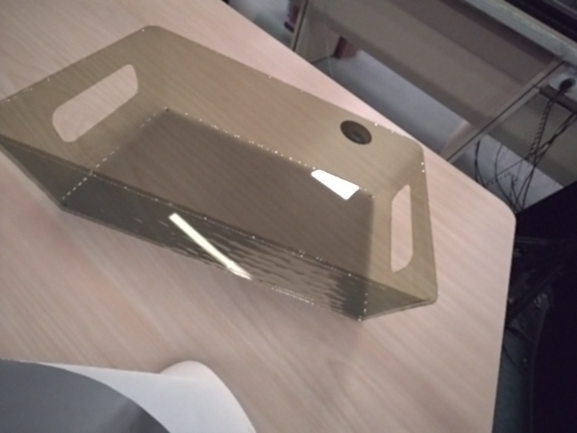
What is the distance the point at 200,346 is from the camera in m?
0.16

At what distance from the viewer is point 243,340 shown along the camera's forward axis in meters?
0.17

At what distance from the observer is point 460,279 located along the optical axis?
9.85 inches

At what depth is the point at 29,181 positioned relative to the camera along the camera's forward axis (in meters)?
0.18

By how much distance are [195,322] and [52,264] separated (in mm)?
103

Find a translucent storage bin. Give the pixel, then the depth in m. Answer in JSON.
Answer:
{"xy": [237, 146], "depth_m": 0.253}

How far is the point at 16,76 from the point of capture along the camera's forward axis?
0.23 meters

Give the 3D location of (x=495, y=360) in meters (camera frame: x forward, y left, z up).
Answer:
(0.212, -0.185, -0.129)

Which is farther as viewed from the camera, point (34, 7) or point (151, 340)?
point (34, 7)

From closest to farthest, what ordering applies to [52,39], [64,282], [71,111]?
[64,282] < [71,111] < [52,39]

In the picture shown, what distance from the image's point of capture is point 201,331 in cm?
16.2

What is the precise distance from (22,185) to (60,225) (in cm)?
4.7

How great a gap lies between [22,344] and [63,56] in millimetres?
293

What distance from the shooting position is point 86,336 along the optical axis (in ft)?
0.47

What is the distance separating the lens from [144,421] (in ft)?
0.43

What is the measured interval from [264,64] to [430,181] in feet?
0.99

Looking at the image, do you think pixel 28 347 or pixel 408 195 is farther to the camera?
pixel 408 195

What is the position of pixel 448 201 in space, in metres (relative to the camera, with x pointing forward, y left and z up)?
(0.314, -0.212, 0.019)
